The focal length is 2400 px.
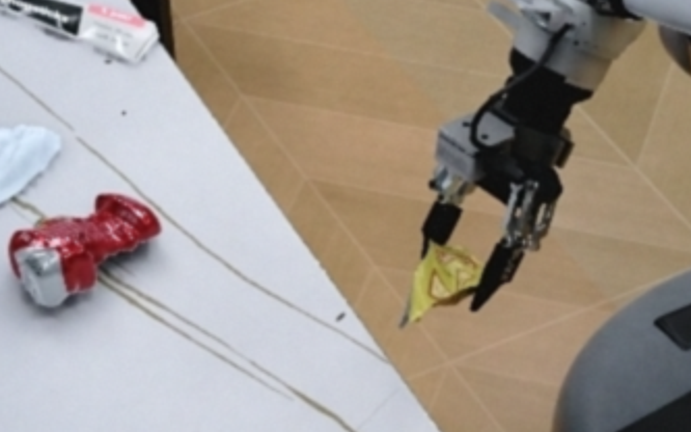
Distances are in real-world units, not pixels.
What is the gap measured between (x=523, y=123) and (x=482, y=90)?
1.526m

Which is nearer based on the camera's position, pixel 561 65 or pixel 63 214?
pixel 561 65

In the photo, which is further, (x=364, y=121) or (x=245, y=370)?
(x=364, y=121)

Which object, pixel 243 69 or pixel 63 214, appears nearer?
pixel 63 214

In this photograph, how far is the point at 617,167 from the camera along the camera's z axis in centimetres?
317.1

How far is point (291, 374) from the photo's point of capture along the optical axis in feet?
6.028

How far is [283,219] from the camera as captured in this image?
6.469ft

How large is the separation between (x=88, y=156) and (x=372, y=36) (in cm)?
140.0

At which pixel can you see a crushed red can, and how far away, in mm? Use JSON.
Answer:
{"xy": [123, 223], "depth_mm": 1924}

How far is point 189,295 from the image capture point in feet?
6.256

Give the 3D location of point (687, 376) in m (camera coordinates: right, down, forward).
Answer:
(0.356, 0.167, 2.486)

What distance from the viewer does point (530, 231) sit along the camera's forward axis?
179.7 centimetres

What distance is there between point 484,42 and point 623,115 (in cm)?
24.8

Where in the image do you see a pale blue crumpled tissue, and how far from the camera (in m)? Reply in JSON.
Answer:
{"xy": [5, 160], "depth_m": 2.006}

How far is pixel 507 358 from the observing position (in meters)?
2.910

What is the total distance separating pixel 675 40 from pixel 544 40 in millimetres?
421

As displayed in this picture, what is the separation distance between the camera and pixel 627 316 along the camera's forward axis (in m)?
2.577

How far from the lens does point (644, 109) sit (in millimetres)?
3261

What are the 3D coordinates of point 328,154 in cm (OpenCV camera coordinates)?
(-2.2, -8.2, 320.8)

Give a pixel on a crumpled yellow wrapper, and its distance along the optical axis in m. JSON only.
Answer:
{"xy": [436, 287], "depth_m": 1.813}
